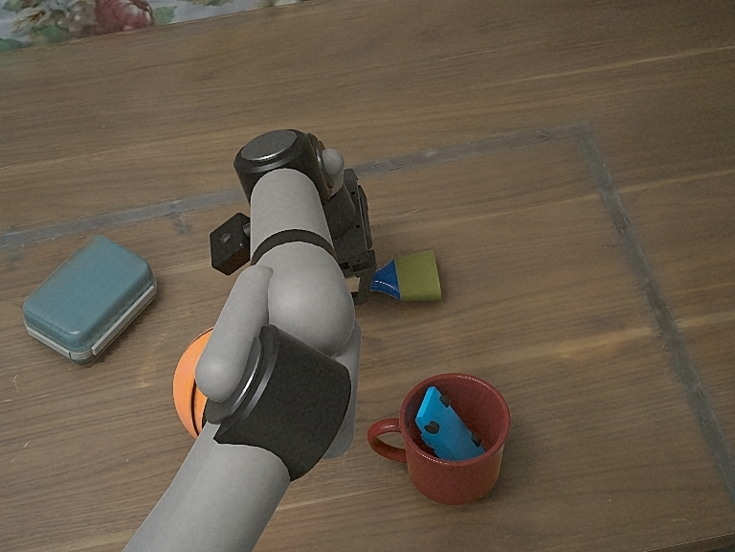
**Find the depth of the spot at (40, 357). (in meters) Just the number.**
1.50

**depth check: the spot at (139, 183) vs the blue toy car at pixel (434, 416), which is farther**
spot at (139, 183)

**Find the depth of the teal case at pixel (64, 307). (in meters) Just the number.**
1.47

